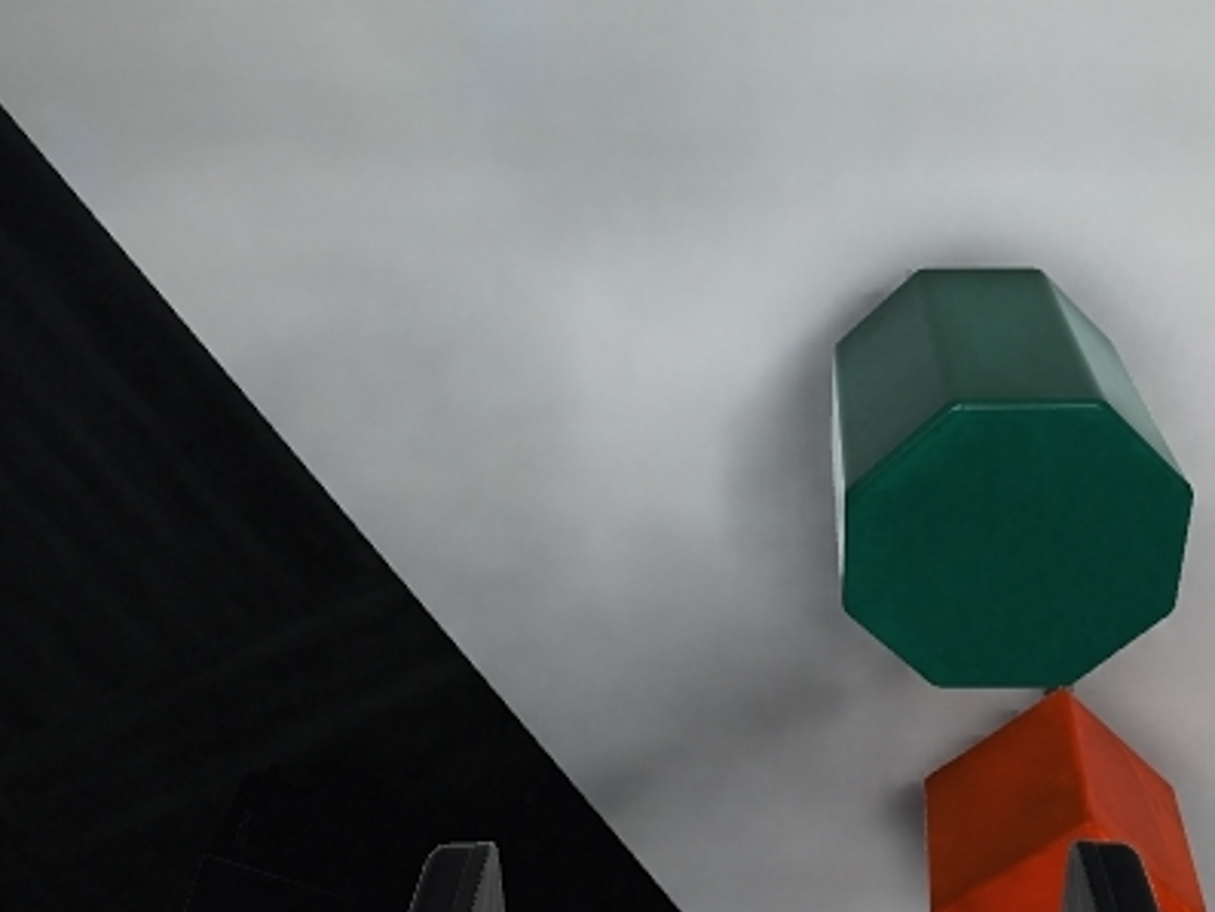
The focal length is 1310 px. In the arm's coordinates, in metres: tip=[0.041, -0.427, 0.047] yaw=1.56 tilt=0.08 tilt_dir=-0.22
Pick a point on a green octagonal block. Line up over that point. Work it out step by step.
Green octagonal block: pixel (1042, 549)
Where the gripper would land: (787, 563)
Error right in the picture ≈ 0.028 m
Error up in the picture ≈ 0.029 m
Picture right, in the arm's axes = (cos(yaw), sin(yaw)) = (cos(1.56), sin(1.56)) = (0.011, 1.000)
Picture up, in the arm's axes = (-sin(yaw), cos(yaw)) = (-1.000, 0.011)
Move = error right * picture right + error up * picture up = 0.028 * (0.011, 1.000) + 0.029 * (-1.000, 0.011) = (-0.029, 0.028) m
Goal = tip + move = (0.041, -0.427) + (-0.029, 0.028) = (0.012, -0.399) m
Length of the move = sqrt((-0.029)^2 + 0.028^2) = 0.040 m
Lined up before moving (within 0.02 m)? 0.040 >= 0.02, so no
